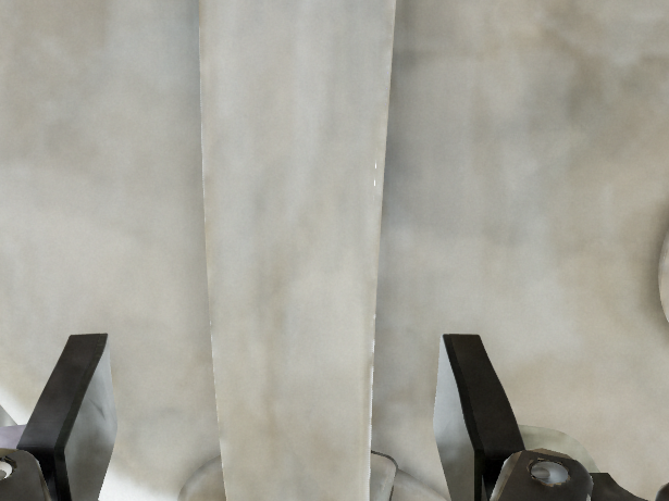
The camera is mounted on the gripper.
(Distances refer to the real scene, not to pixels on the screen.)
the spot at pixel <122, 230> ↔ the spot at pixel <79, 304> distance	25mm.
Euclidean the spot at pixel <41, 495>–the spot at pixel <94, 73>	112mm.
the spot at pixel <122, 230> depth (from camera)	212mm.
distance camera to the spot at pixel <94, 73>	195mm.
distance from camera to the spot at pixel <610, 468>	194mm.
